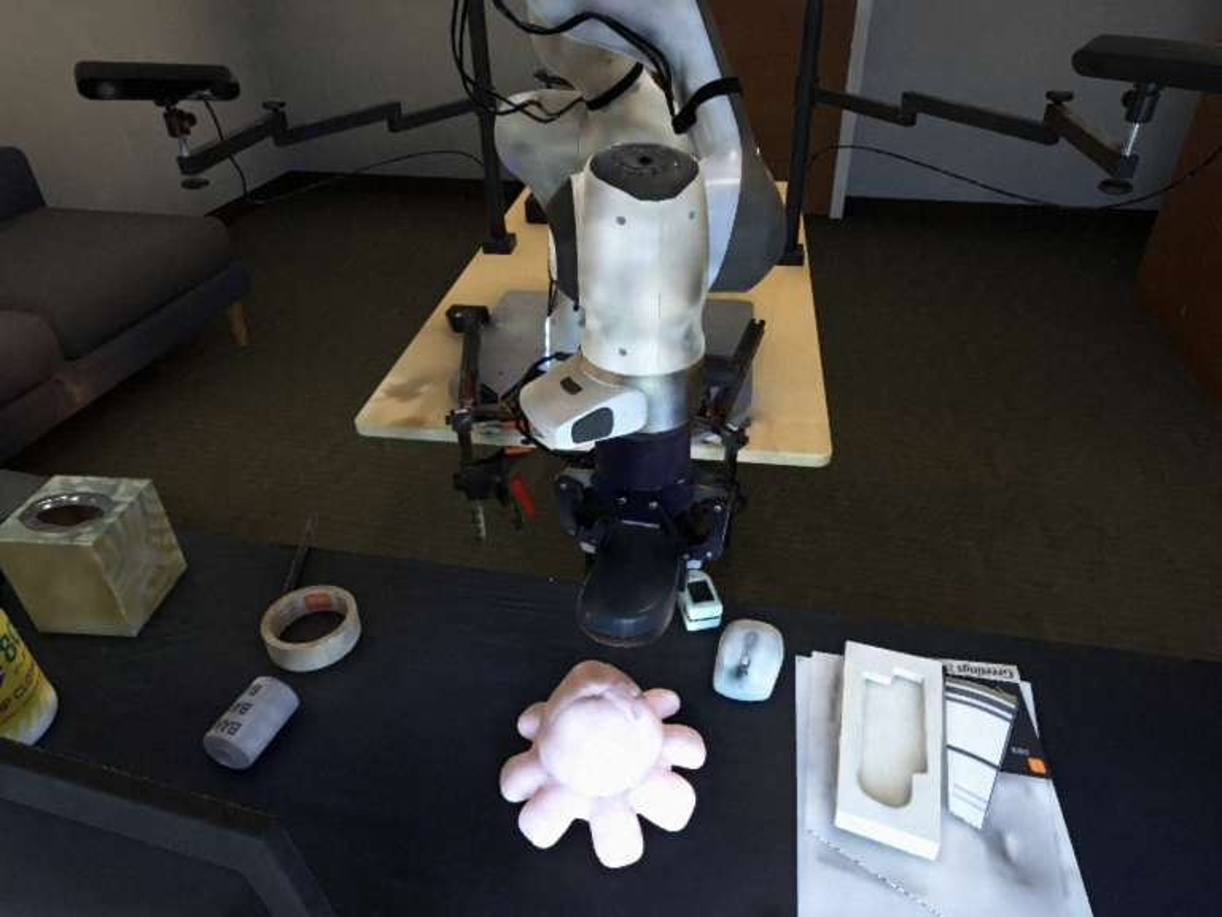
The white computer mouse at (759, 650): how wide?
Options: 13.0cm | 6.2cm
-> 6.2cm
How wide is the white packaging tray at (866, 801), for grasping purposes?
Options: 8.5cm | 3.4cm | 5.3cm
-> 8.5cm
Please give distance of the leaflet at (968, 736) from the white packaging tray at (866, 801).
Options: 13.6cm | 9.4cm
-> 13.6cm
